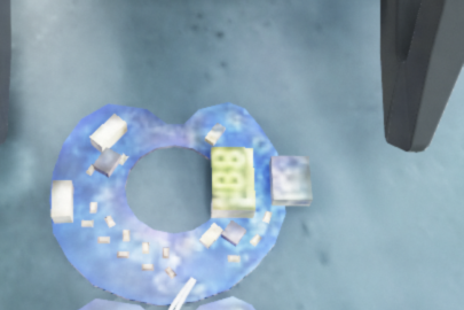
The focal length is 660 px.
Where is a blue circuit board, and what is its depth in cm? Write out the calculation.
Pixel: (107, 252)
Opposite edges: (87, 279), (246, 110)
Apparent span = sqrt((246 - 87)^2 + (279 - 110)^2) = 232 px
Real span ≈ 5.0 cm
Distance = focal length * real span / apparent span = 660 * 5.0 / 232 = 14.2 cm
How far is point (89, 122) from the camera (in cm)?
14.3
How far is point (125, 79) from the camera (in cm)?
14.9
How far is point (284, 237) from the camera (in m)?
0.134
